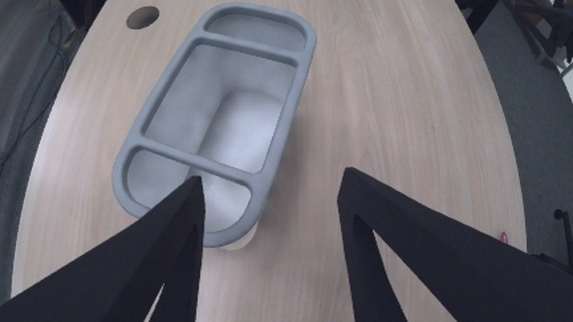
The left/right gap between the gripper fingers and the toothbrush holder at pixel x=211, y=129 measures 4 cm to the left.
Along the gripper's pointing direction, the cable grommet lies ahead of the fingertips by 30 cm.
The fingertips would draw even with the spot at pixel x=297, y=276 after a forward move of 5 cm.
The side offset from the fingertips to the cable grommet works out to 16 cm to the left.
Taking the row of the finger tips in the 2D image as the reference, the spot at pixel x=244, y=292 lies below it.
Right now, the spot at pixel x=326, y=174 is 17 cm from the gripper tips.
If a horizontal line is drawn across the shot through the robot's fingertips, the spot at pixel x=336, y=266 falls below it.
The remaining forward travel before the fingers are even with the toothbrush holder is 15 cm.
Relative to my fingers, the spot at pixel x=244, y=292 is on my left.
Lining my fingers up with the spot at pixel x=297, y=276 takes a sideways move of 3 cm to the right.
